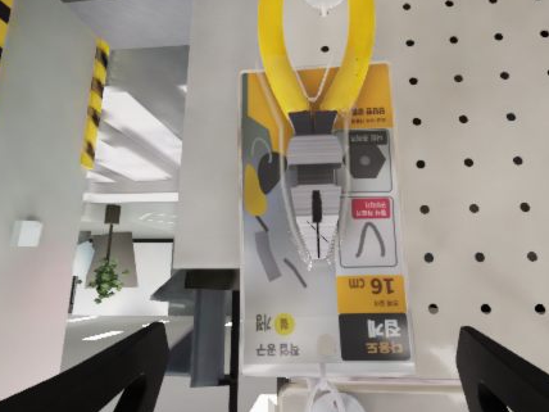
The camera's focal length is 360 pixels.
What two moves in the plane perpendicular to the gripper's axis would put the TCP in line with the yellow pliers at (318,222), in cm? Number only. Count right and down as positive.
0.3, -2.0

How far away from the fingertips is point (316,10), in cm? Number only.
23.1

Is point (346,384) to your left, gripper-wise? Return a boolean.
false

